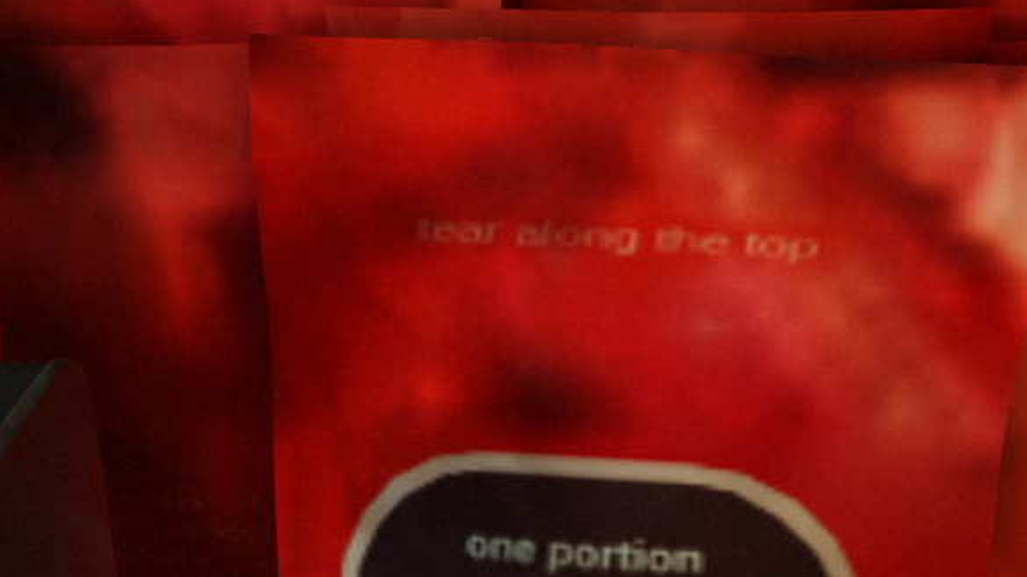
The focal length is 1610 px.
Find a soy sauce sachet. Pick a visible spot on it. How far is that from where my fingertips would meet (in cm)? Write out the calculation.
Where the fingertips would meet: at (609, 487), depth: about 8.6 cm
Soy sauce sachet: at (560, 394), depth: about 9.0 cm
Forward = object depth - fingertip depth = 9.0 - 8.6 = 0.4 cm
Right of the fingertips: about -0.3 cm
Down from the fingertips: about -0.5 cm
Straight-line distance = sqrt(forward^2 + right^2 + down^2) = sqrt(0.4^2 + (-0.3)^2 + (-0.5)^2) = 0.7 cm
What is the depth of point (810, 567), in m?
0.093
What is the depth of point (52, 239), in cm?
11.4
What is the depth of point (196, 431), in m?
0.119
